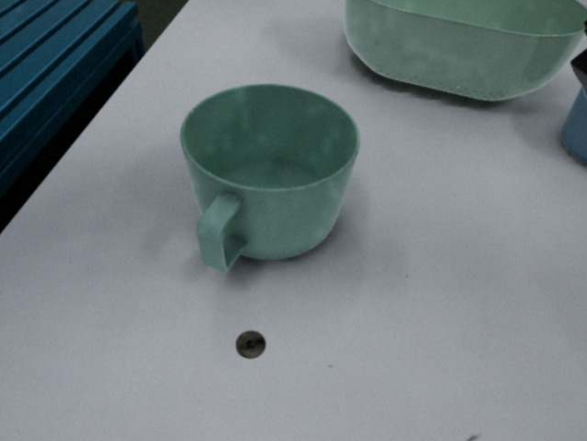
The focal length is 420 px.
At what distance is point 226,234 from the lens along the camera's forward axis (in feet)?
0.990

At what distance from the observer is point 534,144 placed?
447mm

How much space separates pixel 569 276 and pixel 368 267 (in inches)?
6.20

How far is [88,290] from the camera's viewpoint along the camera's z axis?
295mm

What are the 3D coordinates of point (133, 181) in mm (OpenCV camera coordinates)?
(-141, -34, 373)

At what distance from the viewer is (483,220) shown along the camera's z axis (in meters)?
0.365

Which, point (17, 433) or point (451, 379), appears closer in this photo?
point (17, 433)

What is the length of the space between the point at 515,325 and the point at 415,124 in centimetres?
24.3

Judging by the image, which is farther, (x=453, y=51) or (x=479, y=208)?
(x=453, y=51)

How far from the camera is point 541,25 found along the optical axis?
0.514m

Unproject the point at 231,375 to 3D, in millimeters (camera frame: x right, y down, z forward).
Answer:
(-38, 95, 260)

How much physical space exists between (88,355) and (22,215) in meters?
0.146

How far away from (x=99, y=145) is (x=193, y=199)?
121 millimetres

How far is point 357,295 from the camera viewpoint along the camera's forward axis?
0.305m

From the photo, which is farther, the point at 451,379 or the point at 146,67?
the point at 146,67

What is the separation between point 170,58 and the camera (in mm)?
528

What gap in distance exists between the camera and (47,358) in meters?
0.261
